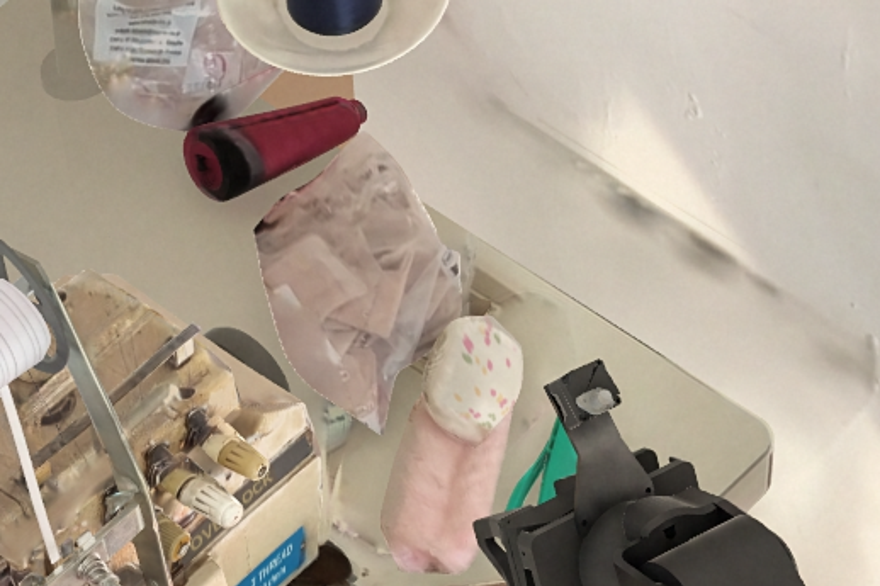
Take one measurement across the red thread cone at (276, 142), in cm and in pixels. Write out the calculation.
Actual size ≈ 3.6 cm
Edges: (270, 110), (283, 173)
Apparent size = √((283 - 270)² + (173 - 110)²) = 64 px
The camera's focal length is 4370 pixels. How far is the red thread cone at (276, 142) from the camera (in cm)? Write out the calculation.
Depth = focal length × actual size / apparent size = 4370 × 3.6 / 64 = 245.8 cm
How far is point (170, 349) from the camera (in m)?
2.131
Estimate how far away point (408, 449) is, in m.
2.349
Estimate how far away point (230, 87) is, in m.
2.484
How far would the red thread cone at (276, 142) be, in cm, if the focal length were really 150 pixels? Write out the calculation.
Depth = focal length × actual size / apparent size = 150 × 3.6 / 64 = 8.4 cm
